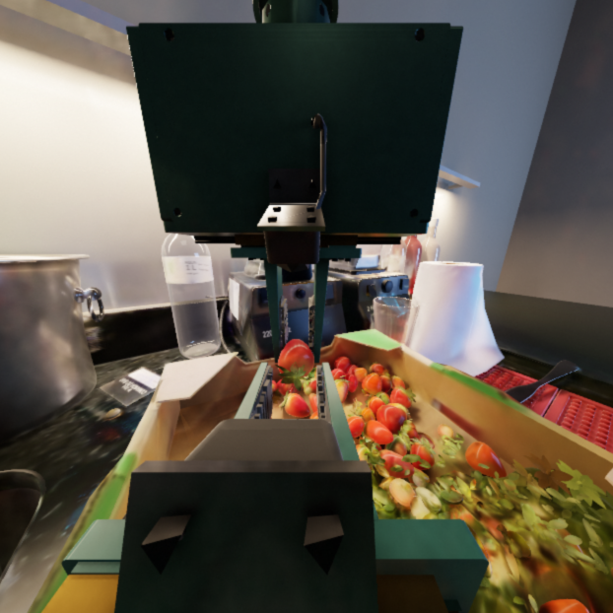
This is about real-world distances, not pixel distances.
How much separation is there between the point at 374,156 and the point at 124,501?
0.824 ft

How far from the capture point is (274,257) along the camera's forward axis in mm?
86

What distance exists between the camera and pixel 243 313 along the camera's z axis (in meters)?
0.342

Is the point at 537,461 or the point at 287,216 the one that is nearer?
the point at 287,216

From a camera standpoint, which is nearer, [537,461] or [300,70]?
[300,70]

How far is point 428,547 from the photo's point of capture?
4.2 centimetres

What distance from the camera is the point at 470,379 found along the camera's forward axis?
0.223m

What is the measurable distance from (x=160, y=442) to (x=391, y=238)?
267 mm

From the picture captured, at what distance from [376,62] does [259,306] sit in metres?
0.270

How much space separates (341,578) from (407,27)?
16.9 cm

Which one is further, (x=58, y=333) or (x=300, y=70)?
(x=58, y=333)

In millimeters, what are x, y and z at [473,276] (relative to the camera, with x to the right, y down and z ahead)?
(257, -46, 298)

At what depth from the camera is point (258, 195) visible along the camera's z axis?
0.102m

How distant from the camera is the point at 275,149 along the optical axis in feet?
0.314

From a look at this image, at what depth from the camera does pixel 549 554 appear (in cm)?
11.9

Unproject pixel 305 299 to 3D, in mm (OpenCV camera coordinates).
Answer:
(-3, -14, 351)

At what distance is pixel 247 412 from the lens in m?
0.083
